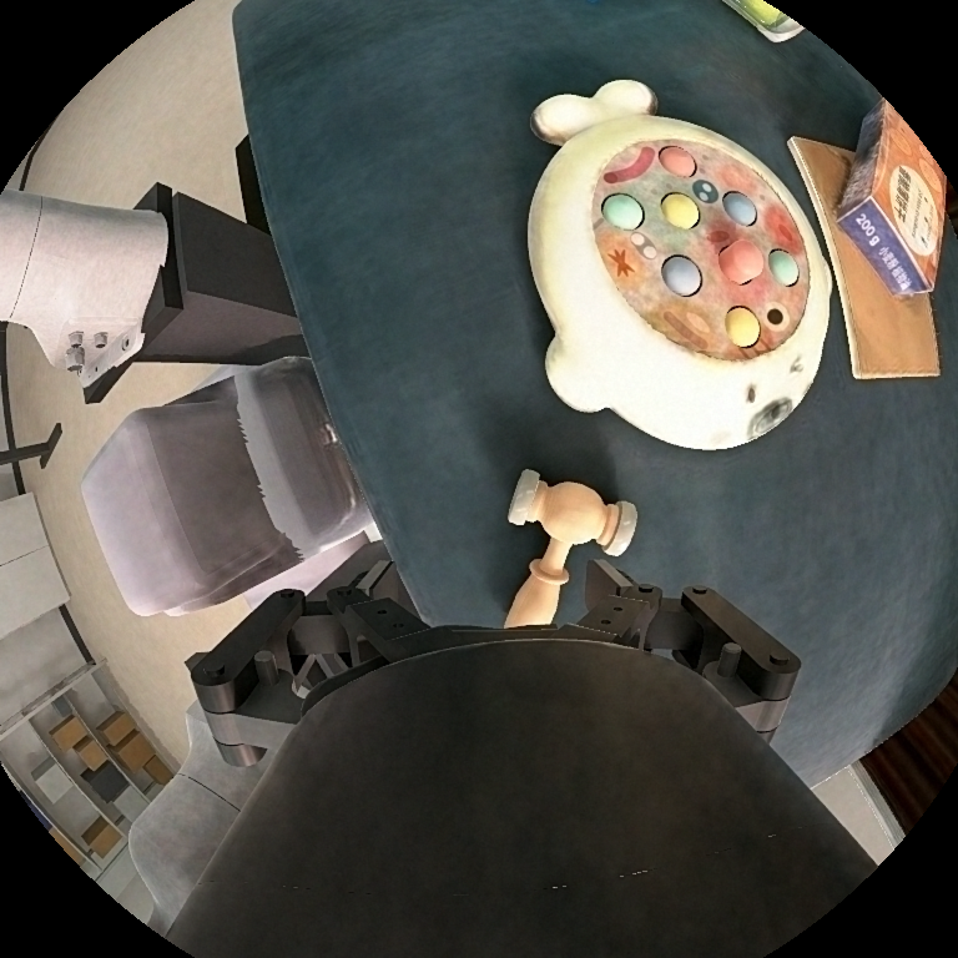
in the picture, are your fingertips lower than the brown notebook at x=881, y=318 yes
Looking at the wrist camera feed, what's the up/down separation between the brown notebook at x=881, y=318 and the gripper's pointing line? 6.8 in up
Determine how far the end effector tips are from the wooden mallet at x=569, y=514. 2.6 in
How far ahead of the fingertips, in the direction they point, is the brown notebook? 0.5 in
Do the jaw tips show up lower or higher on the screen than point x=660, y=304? lower
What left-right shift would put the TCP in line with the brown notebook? 12.4 in to the right
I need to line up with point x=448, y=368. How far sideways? 1.0 in to the left
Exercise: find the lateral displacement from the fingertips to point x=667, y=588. 5.1 in to the right
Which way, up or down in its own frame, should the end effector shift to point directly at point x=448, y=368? up
